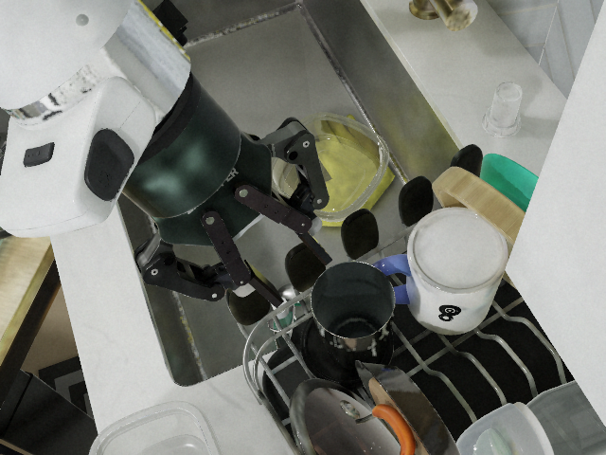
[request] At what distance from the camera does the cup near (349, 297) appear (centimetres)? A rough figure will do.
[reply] 62 cm
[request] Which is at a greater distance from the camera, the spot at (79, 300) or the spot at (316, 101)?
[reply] the spot at (316, 101)
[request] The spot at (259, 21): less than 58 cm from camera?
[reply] no
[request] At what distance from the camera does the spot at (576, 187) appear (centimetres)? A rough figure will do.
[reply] 23 cm
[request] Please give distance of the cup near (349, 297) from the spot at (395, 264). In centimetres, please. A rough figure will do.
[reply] 6 cm
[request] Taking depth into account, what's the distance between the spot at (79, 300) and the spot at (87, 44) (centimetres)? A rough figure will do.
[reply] 50 cm
